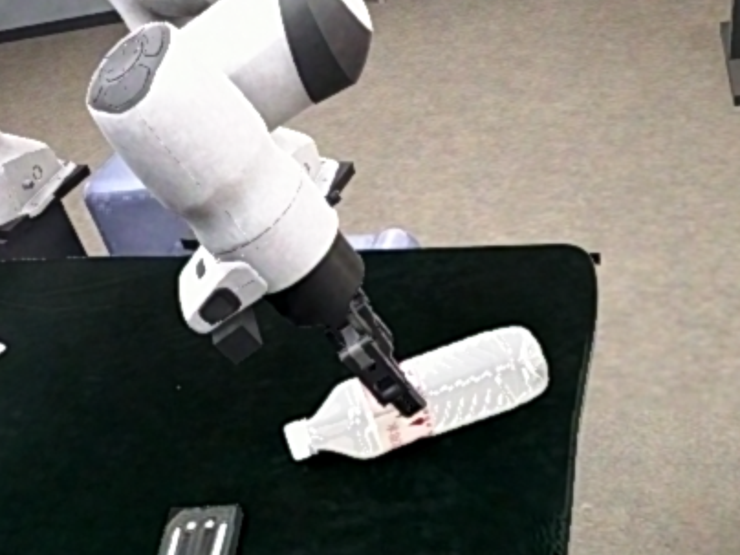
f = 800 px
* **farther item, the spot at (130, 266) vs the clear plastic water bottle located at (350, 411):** The spot at (130, 266).
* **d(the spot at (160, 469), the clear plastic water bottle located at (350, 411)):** 206 millimetres.
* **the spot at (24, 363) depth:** 920 millimetres.
